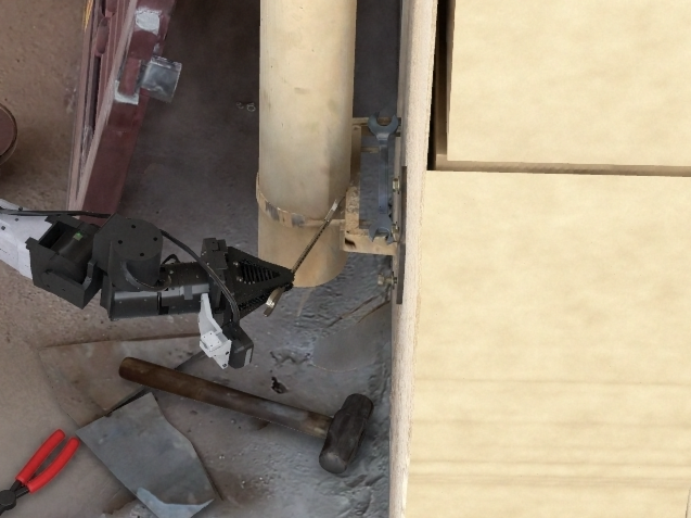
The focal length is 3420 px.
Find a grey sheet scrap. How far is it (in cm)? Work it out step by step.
Location: (160, 481)
Opposite edges: (121, 483), (184, 436)
Span in the image = √((184 − 121)² + (483 − 436)²) = 79 px
Real span ≈ 9.8 cm
Depth = focal length × real span / span in the image = 3420 × 9.8 / 79 = 424.3 cm
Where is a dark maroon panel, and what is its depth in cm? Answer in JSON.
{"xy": [125, 29], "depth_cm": 406.4}
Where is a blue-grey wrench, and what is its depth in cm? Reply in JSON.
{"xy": [383, 150], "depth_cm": 402.3}
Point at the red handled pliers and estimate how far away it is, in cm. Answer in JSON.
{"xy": [9, 495], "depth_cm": 411.3}
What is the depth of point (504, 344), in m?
3.427
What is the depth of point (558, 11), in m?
3.086
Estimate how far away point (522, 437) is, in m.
3.540
